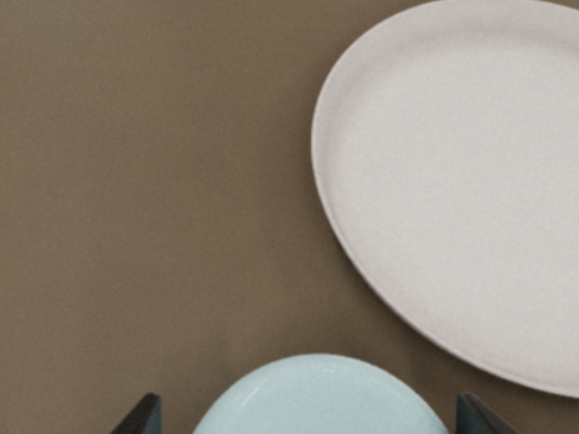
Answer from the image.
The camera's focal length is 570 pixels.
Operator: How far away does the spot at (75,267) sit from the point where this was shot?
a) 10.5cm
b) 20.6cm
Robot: b
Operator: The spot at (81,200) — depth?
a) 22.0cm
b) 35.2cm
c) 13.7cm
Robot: a
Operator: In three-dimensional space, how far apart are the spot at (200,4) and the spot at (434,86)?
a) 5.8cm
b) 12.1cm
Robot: b
